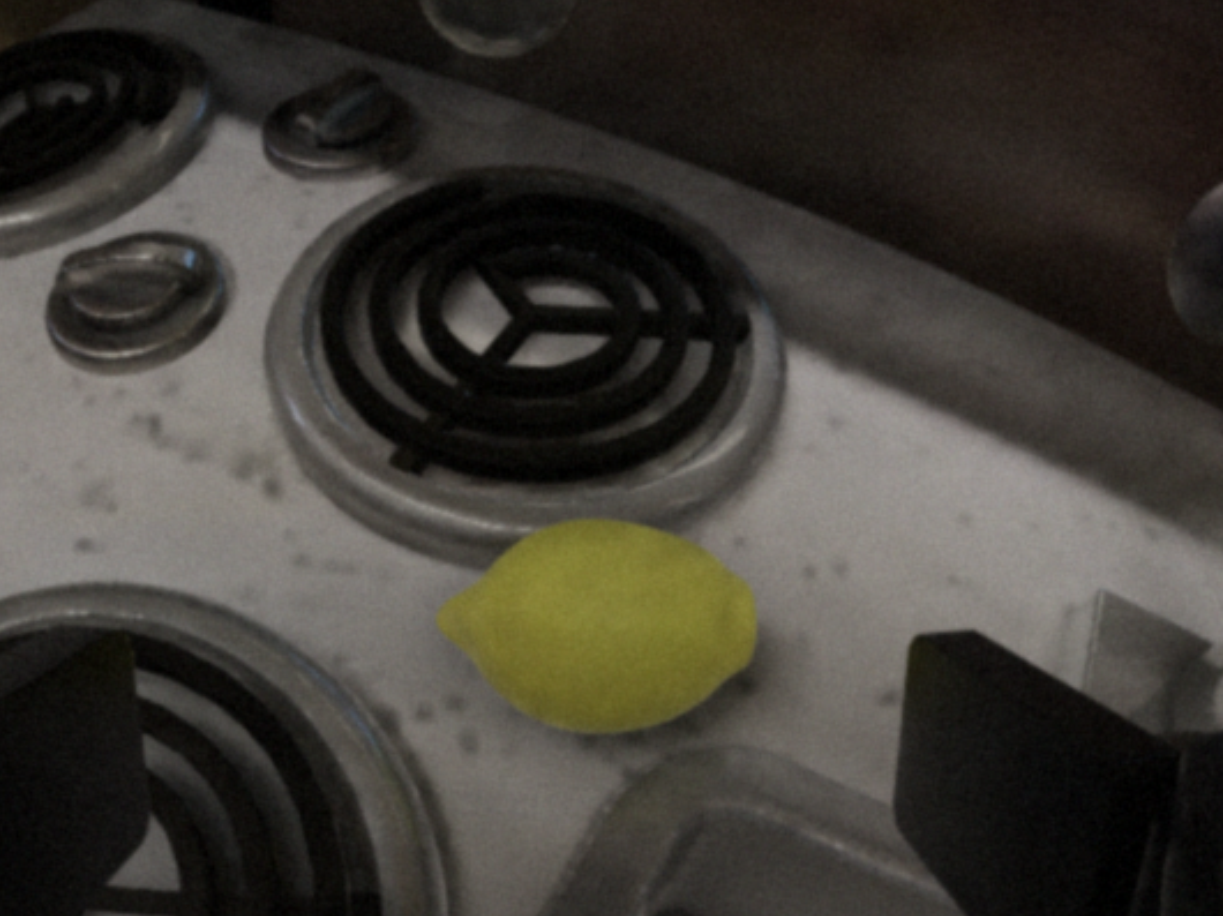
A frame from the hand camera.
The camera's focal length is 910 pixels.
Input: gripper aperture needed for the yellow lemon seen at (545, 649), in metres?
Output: Something like 0.043 metres.
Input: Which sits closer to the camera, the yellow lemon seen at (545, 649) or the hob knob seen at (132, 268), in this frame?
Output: The nearer one is the yellow lemon.
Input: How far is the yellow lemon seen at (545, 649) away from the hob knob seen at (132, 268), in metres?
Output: About 0.152 metres.
